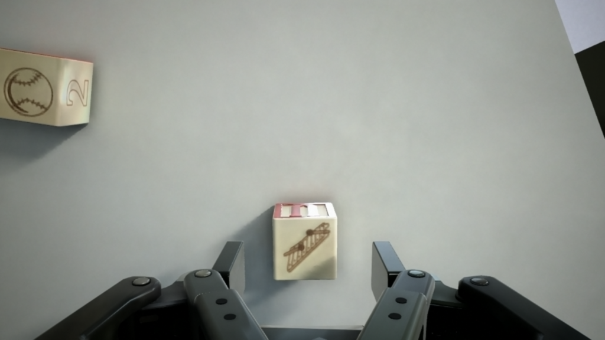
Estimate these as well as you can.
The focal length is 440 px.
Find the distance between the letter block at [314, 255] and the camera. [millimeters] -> 205 mm
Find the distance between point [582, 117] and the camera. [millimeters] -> 227 mm
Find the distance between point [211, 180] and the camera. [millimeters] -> 229 mm
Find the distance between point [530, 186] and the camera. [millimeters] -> 232 mm
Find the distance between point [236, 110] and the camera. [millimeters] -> 223 mm
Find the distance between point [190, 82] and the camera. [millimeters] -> 221 mm
